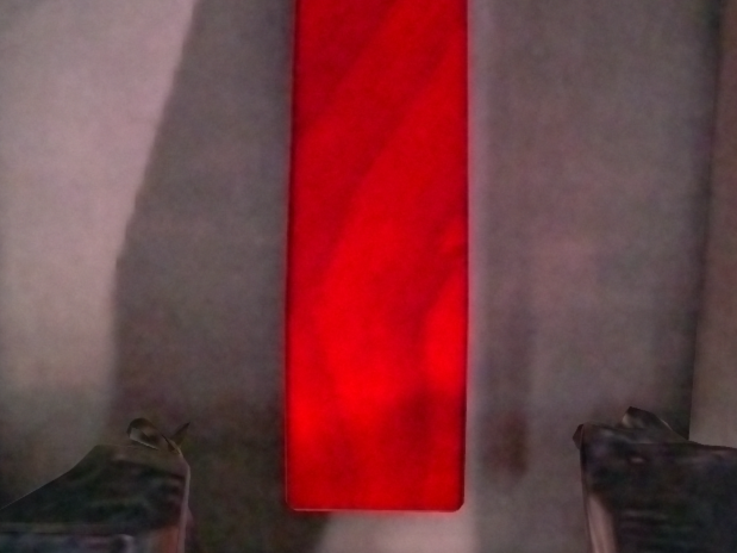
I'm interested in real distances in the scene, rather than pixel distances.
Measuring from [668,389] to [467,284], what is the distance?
38mm

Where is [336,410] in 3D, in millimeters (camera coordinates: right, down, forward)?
(-2, 10, 105)

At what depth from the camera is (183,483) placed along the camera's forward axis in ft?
0.275

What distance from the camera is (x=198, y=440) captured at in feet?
0.446

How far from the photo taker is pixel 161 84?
12.9cm

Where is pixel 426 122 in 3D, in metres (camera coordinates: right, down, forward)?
(0.005, -0.012, 0.107)

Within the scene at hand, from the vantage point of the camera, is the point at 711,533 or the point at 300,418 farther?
the point at 300,418

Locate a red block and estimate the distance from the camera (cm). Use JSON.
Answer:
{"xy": [356, 259], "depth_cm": 10.4}

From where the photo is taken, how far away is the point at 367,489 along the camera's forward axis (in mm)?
106

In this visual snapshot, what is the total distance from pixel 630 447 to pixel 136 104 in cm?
6.3

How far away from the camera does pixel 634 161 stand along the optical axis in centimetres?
12.9

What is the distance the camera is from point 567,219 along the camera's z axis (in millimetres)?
131

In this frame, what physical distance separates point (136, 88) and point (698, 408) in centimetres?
6.1

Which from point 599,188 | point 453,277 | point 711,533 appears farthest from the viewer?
point 599,188

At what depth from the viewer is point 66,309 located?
5.25 inches

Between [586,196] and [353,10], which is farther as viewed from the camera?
[586,196]

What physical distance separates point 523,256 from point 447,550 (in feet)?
0.102

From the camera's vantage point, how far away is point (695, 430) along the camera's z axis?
0.132 metres
